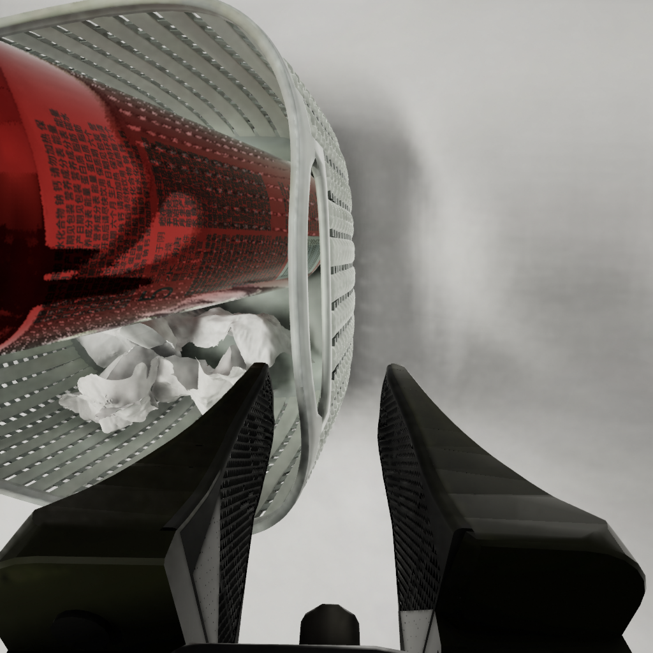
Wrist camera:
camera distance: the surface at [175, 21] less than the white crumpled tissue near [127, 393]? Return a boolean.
true
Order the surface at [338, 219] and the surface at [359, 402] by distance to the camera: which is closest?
the surface at [338, 219]
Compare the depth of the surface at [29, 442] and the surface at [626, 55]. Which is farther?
the surface at [29, 442]
